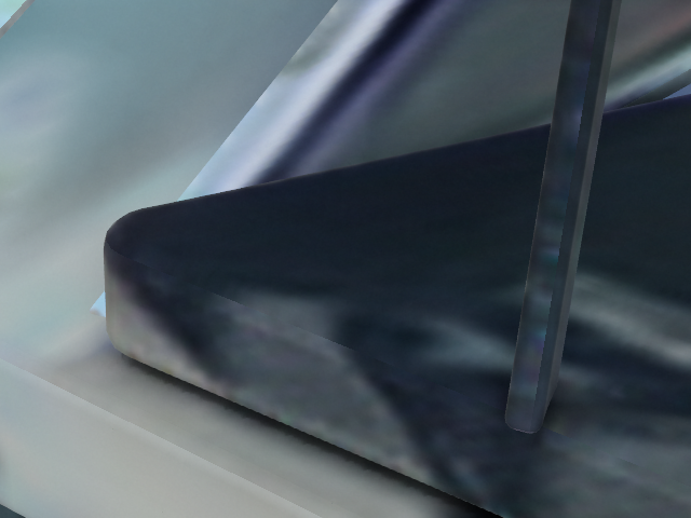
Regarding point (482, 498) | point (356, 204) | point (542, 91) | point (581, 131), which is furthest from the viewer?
point (542, 91)

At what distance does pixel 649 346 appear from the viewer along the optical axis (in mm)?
519

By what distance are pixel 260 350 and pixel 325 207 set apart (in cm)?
3.3

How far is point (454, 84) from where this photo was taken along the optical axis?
604 mm

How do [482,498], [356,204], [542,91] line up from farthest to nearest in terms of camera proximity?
[542,91], [356,204], [482,498]

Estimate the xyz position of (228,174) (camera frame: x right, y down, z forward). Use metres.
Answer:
(-0.021, -0.015, 0.597)

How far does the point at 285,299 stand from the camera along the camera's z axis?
532mm

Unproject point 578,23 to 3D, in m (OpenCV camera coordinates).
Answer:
(0.033, -0.033, 0.464)

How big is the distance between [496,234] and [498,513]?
5.3cm

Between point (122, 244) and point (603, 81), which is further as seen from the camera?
point (122, 244)

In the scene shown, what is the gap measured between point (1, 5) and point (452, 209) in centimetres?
10.2

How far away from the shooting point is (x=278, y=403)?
0.539 meters

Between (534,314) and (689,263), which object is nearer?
(534,314)

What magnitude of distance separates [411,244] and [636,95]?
0.223 feet

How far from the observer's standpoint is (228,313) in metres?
0.537

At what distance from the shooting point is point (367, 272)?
0.539m

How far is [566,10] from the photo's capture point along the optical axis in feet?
2.014

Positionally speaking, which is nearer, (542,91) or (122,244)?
(122,244)

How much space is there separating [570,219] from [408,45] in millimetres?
139

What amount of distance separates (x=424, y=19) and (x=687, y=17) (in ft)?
0.165

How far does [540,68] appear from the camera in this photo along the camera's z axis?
603 mm

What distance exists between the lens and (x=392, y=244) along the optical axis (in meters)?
0.546

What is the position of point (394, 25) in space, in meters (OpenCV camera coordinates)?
(0.009, -0.044, 0.620)
